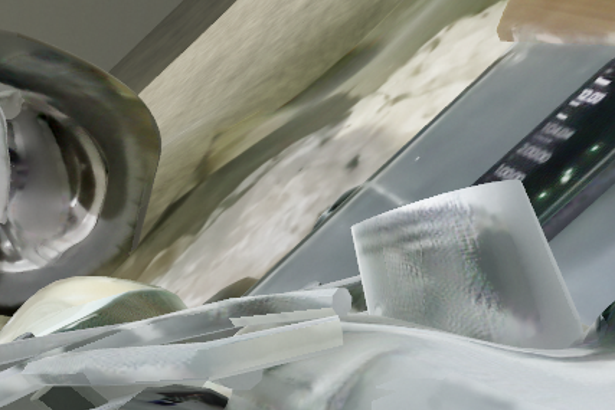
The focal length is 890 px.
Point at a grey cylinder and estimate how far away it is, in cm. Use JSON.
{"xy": [519, 292], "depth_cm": 24.1}
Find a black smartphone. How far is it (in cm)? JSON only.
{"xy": [549, 176], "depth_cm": 43.6}
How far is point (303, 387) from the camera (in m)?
0.202
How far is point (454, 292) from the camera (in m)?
0.239
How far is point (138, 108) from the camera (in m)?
1.288
